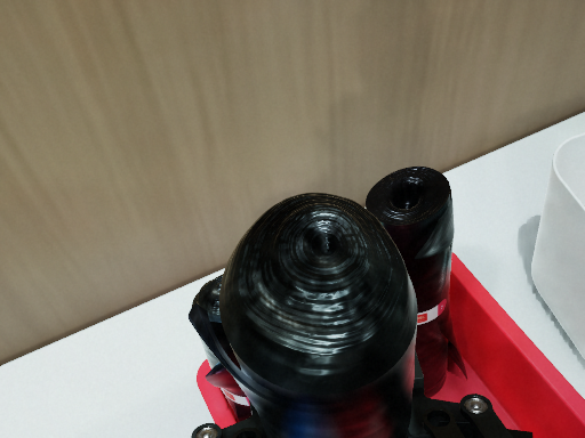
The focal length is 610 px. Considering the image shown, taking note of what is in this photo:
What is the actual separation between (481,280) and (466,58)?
0.167m

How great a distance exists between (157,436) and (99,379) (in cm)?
6.4

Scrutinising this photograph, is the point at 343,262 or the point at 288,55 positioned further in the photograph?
the point at 288,55

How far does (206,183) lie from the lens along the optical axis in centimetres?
42.4

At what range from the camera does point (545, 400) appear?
1.131 ft

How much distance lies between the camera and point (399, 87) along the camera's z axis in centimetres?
44.5

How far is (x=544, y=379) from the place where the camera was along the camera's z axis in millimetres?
337

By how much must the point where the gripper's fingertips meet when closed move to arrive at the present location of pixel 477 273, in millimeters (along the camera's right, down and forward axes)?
(130, -3, 296)

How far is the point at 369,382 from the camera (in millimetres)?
105

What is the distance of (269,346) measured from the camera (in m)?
0.106

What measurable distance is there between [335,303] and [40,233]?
1.073ft

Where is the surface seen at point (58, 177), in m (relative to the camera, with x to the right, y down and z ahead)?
(-0.139, -0.025, 0.366)

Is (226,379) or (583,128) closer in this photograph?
(226,379)

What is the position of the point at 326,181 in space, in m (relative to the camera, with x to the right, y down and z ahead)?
(0.026, -0.029, 0.482)

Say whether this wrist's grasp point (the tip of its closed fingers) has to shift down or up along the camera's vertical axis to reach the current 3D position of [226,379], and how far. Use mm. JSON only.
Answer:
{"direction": "down", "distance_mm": 32}

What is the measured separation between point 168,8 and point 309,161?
16.8 centimetres

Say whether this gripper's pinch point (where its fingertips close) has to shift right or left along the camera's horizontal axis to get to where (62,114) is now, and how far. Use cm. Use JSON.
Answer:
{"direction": "left", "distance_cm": 13.8}

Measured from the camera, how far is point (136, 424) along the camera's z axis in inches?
16.28

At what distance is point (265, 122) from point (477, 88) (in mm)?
185

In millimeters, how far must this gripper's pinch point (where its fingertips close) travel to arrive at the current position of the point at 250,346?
73

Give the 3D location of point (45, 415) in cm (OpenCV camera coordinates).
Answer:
(-17.0, 13.6, 42.3)

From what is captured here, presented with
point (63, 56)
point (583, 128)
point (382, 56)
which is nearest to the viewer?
point (63, 56)

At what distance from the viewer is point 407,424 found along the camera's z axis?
0.465 ft

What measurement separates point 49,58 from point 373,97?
8.73 inches

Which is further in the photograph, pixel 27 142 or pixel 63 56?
pixel 27 142

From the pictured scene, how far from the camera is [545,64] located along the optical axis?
50.6cm

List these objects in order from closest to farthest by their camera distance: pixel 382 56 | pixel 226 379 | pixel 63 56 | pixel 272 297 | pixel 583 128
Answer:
1. pixel 272 297
2. pixel 226 379
3. pixel 63 56
4. pixel 382 56
5. pixel 583 128
